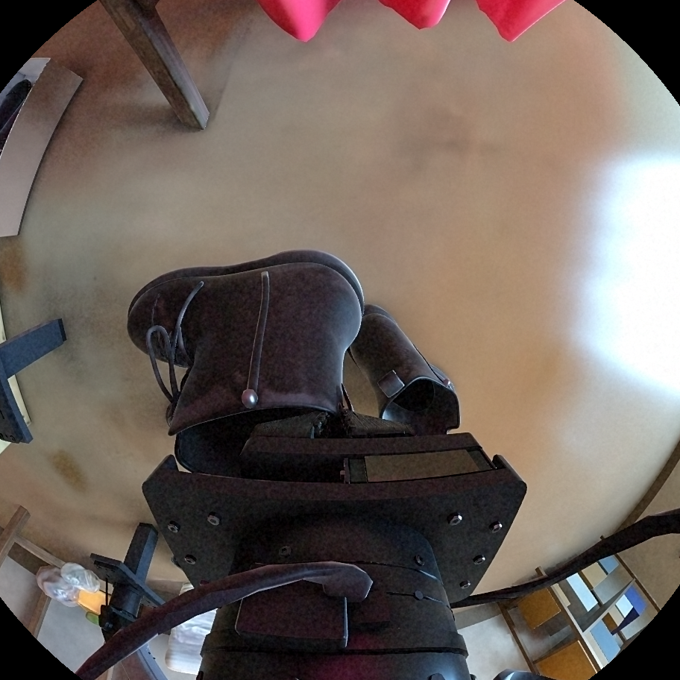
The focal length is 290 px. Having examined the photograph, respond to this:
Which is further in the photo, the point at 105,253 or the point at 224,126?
the point at 105,253

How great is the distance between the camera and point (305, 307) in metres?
0.188

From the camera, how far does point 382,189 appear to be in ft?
1.126

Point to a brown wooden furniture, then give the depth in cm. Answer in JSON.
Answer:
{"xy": [183, 106], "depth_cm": 22.7}

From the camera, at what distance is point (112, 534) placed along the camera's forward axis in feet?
1.598

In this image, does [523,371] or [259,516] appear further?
[523,371]

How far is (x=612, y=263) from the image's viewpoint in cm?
44.1

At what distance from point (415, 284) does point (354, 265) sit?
0.092 m

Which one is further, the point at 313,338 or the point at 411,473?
the point at 313,338

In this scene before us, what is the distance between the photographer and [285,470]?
0.073 m

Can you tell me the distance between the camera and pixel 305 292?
19.9 centimetres

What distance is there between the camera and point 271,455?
7.2 cm

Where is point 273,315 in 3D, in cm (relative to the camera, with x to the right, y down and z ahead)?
(-4.2, -1.5, 17.7)

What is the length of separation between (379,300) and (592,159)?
1.898ft

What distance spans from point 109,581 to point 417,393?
1383 millimetres

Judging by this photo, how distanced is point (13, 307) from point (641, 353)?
161.7 cm

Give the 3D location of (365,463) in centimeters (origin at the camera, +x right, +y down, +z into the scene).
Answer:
(0.7, 3.2, 6.9)

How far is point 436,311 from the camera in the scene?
0.411 meters
